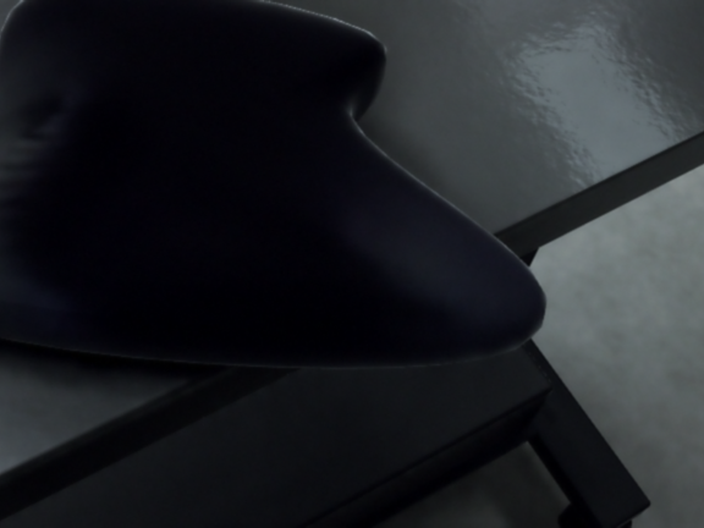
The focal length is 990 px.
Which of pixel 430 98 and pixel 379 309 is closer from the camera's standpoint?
pixel 379 309

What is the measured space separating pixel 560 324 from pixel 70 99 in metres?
1.022

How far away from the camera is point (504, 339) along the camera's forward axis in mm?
174

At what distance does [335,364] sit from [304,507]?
0.663m

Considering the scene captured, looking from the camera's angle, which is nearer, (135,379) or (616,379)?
(135,379)

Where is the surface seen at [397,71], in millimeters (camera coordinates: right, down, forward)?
(11, -45, 229)

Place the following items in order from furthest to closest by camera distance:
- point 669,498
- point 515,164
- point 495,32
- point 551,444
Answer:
point 669,498 > point 551,444 > point 495,32 > point 515,164

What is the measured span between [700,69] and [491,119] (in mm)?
59

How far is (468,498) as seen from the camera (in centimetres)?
102.8

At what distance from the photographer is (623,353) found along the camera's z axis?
1140 millimetres

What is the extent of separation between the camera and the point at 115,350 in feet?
0.560

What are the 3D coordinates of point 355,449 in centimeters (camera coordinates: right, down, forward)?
(0.3, 15.8, 84.2)

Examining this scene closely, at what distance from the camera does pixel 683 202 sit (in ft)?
4.164

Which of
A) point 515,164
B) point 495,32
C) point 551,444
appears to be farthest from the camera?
point 551,444

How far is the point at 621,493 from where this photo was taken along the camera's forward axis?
0.943 m

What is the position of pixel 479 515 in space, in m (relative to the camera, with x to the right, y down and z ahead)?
(0.133, 0.261, 1.019)

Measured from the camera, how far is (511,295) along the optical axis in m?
0.171

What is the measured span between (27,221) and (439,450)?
718mm

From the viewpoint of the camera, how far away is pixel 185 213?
167 millimetres

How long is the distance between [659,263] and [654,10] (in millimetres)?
1012

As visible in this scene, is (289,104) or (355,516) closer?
(289,104)

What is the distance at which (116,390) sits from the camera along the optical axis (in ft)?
0.591

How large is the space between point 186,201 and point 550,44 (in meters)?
0.113
